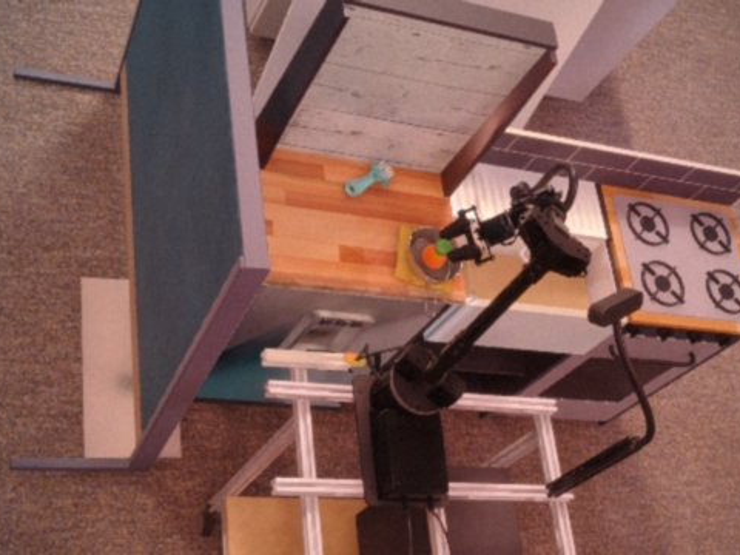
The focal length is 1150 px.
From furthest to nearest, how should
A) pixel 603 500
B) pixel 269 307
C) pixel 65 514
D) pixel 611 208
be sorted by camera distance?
pixel 603 500, pixel 611 208, pixel 65 514, pixel 269 307

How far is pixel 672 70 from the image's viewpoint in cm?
323.8

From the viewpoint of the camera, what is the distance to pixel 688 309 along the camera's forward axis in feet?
6.705

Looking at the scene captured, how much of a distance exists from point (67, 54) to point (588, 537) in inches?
58.02

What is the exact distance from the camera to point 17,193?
2197mm

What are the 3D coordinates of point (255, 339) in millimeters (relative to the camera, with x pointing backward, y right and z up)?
(-1925, -192, -105)

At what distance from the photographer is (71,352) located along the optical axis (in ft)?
6.865

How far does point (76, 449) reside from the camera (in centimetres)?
201.2

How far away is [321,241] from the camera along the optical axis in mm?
1781

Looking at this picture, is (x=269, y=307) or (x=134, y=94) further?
(x=134, y=94)

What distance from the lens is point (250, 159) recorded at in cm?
148.5

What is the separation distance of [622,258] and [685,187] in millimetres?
229

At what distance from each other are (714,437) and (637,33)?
3.177 ft

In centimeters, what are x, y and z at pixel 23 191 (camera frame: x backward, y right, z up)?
(-220.4, -65.9, 16.3)

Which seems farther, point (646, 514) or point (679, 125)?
point (679, 125)

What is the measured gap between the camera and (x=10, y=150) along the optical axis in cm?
223.3

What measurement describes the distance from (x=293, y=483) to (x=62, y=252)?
836mm
